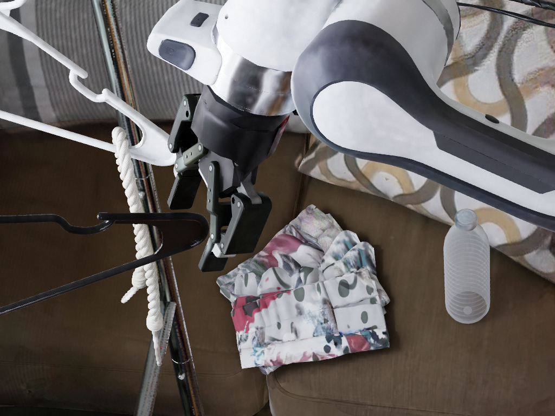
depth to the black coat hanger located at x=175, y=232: 6.1 ft.
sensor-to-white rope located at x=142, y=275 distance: 7.2 ft.
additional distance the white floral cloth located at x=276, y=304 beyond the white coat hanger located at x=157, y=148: 3.2 ft.
